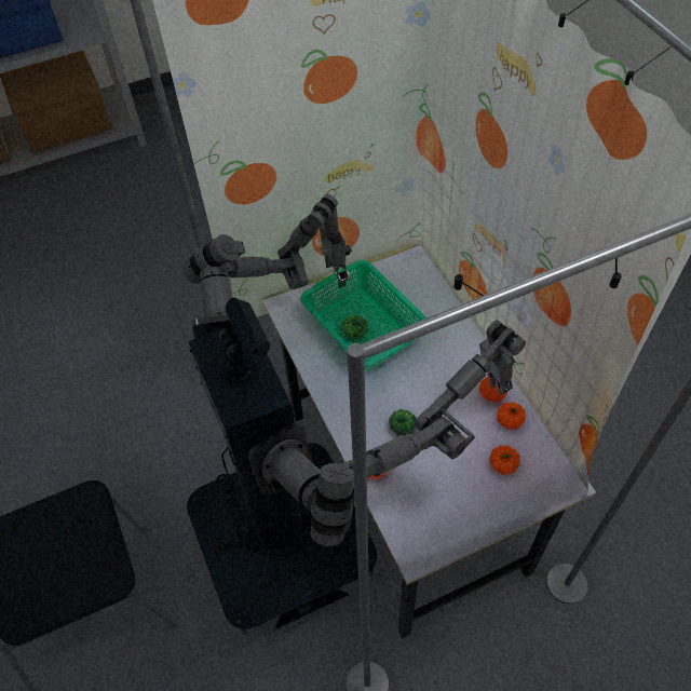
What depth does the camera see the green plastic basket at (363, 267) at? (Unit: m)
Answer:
2.52 m.
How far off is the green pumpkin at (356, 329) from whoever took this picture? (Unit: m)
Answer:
2.42 m.
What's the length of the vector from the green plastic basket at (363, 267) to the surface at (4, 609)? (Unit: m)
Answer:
1.50 m.
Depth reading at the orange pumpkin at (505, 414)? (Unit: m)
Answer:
2.23 m.
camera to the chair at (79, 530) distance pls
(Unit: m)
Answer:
2.41 m.
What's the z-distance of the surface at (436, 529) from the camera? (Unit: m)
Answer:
2.09 m.
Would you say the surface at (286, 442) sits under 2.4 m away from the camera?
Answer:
Yes.
